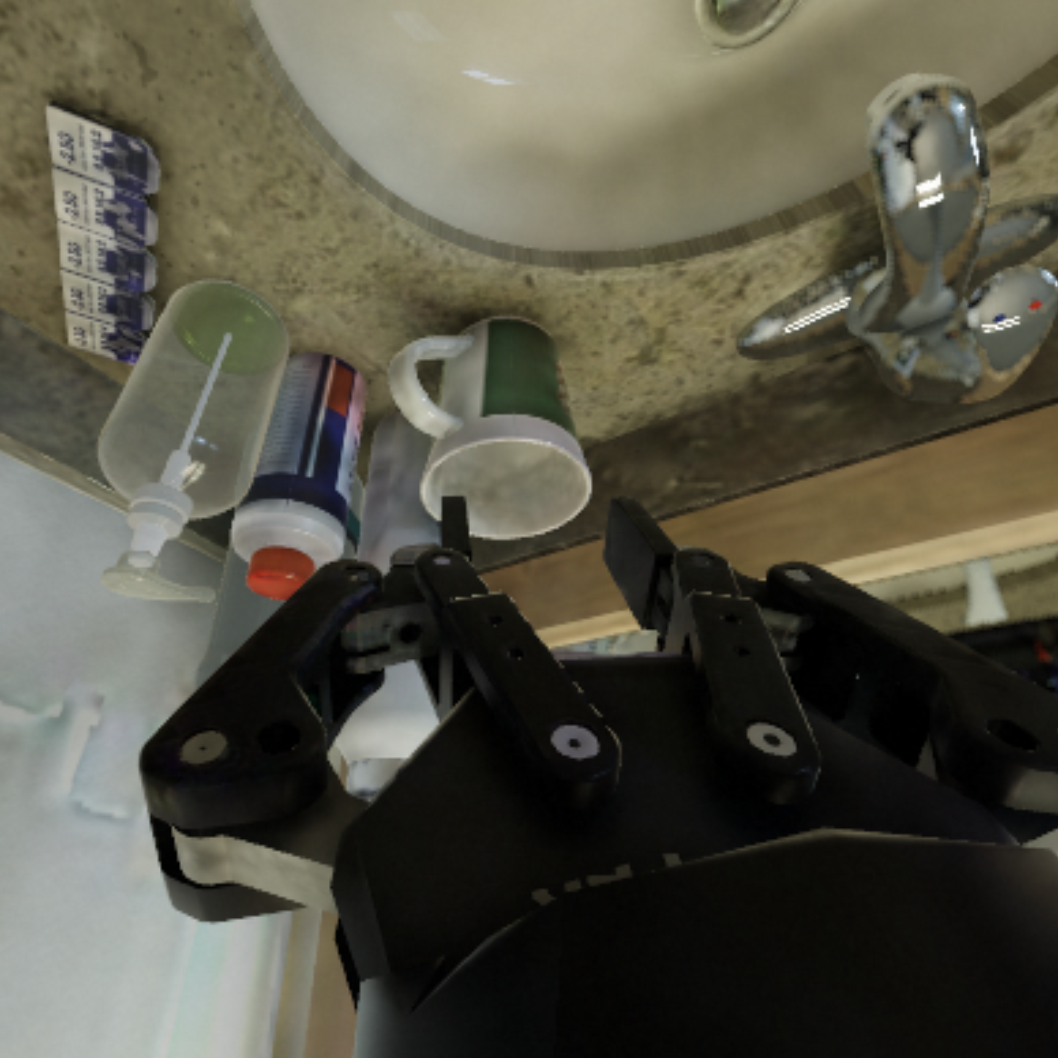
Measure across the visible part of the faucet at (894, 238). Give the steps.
True span ≈ 15.1 cm
Edges: (770, 359), (986, 149)
Span in pixels = √((986 − 770)² + (359 − 149)²) = 301 px
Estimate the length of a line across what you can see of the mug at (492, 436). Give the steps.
True span ≈ 12.6 cm
Edges: (463, 330), (521, 537)
Span in pixels = √((521 − 463)² + (537 − 330)²) = 215 px
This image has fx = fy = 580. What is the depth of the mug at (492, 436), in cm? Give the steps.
Depth = focal length × true span / span in pixels = 580 × 12.6 / 215 = 34.0 cm
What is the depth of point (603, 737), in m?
0.074
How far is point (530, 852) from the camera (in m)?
0.066
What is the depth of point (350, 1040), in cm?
32.9
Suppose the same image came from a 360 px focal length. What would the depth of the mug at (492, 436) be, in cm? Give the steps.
Depth = focal length × true span / span in pixels = 360 × 12.6 / 215 = 21.1 cm
